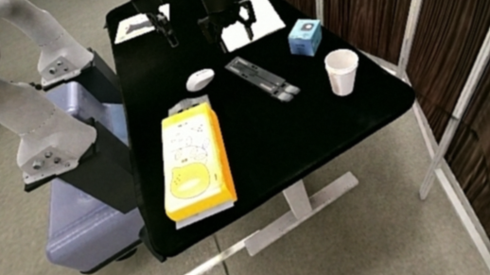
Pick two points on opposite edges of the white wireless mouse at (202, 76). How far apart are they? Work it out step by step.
Actual size ≈ 10.2 cm
Opposite edges: (187, 88), (212, 69)
Size in the image = √((212 − 187)² + (88 − 69)²) = 31 px
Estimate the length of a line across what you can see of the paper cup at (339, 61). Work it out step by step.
Actual size ≈ 7.5 cm
Opposite edges: (325, 61), (357, 61)
Size in the image = 357 − 325 = 32 px
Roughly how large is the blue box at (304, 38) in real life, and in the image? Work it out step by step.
Actual size ≈ 10.7 cm
Opposite edges: (304, 20), (304, 54)
Size in the image = 54 − 20 = 34 px
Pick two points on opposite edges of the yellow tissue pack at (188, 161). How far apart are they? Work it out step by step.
Actual size ≈ 14.2 cm
Opposite edges: (163, 168), (225, 153)
Size in the image = √((225 − 163)² + (168 − 153)²) = 64 px
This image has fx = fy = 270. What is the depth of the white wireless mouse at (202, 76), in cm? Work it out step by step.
Depth = focal length × actual size ÷ size in the image = 270 × 10.2 ÷ 31 = 88.8 cm
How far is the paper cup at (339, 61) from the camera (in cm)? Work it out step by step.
Depth = focal length × actual size ÷ size in the image = 270 × 7.5 ÷ 32 = 63.3 cm
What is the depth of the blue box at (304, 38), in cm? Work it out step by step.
Depth = focal length × actual size ÷ size in the image = 270 × 10.7 ÷ 34 = 85.0 cm
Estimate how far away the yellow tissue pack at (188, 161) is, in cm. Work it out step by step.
Depth = focal length × actual size ÷ size in the image = 270 × 14.2 ÷ 64 = 59.9 cm
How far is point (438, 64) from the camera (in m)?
0.936
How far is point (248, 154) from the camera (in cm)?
66.4
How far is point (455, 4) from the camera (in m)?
0.796
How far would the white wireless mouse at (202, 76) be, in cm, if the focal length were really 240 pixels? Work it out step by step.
Depth = focal length × actual size ÷ size in the image = 240 × 10.2 ÷ 31 = 79.0 cm
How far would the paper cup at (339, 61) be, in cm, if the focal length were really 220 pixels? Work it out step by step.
Depth = focal length × actual size ÷ size in the image = 220 × 7.5 ÷ 32 = 51.6 cm
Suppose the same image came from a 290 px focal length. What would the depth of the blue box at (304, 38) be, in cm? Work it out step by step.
Depth = focal length × actual size ÷ size in the image = 290 × 10.7 ÷ 34 = 91.3 cm
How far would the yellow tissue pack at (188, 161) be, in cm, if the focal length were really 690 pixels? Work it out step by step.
Depth = focal length × actual size ÷ size in the image = 690 × 14.2 ÷ 64 = 153.1 cm
